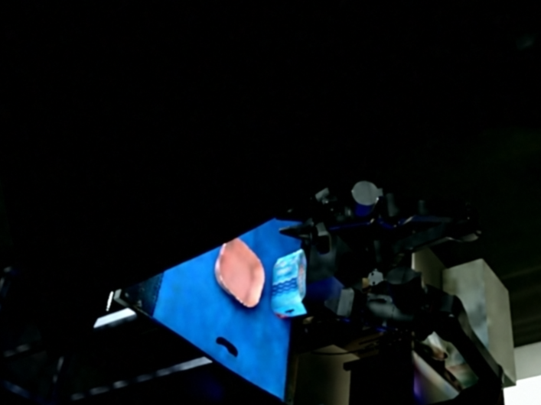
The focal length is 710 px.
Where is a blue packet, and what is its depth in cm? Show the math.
Pixel: (288, 290)
Opposite edges: (272, 284), (305, 283)
Size in the image = sqrt((305 - 272)^2 + (284 - 283)^2) = 33 px
True size: about 7.6 cm
Distance from the camera = focal length * true size / size in the image = 710 * 7.6 / 33 = 163.5 cm
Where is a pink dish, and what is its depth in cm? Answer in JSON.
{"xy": [236, 269], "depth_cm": 149.8}
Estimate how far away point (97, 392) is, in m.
1.73
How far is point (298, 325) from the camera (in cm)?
164.9
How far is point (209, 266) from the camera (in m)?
1.43
